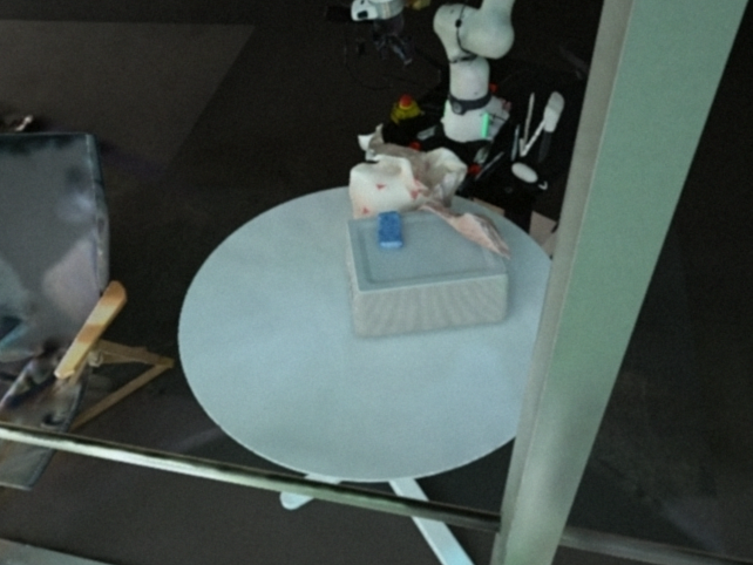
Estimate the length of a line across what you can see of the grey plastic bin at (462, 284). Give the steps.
Physical span ≈ 37.9 cm
Opposite edges: (347, 279), (502, 261)
Span in pixels = √((502 − 347)² + (279 − 261)²) = 156 px
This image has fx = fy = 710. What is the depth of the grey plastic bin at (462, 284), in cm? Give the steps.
Distance = focal length × physical span / span in pixels = 710 × 37.9 / 156 = 172.5 cm
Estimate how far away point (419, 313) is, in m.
1.72
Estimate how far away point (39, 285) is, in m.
2.42
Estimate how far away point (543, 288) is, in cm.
182.4
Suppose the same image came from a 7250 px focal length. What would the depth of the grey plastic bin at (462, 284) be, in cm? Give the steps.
Distance = focal length × physical span / span in pixels = 7250 × 37.9 / 156 = 1761.4 cm
